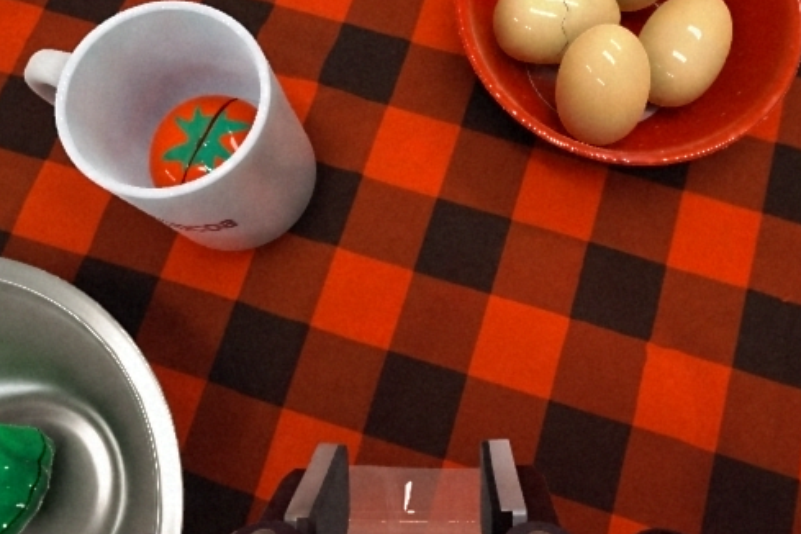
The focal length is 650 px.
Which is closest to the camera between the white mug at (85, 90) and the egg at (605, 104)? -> white mug
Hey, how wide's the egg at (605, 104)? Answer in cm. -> 4.4
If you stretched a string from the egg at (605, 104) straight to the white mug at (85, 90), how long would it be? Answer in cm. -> 22.1
